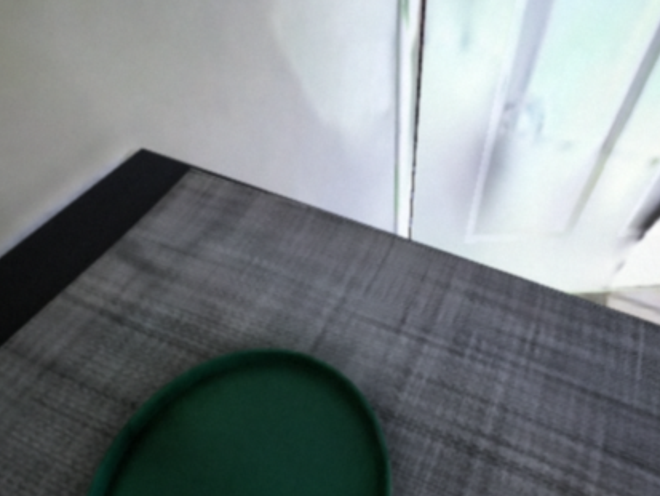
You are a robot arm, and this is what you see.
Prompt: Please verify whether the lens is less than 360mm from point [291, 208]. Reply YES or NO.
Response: YES

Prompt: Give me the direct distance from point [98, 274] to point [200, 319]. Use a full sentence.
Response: Point [98, 274] and point [200, 319] are 52mm apart.

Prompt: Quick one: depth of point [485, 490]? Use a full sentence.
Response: Relative to the camera, point [485, 490] sits at a depth of 124mm.

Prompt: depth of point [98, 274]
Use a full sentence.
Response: Point [98, 274] lies at roughly 197mm from the camera.

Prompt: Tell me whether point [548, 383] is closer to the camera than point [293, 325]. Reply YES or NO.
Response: YES

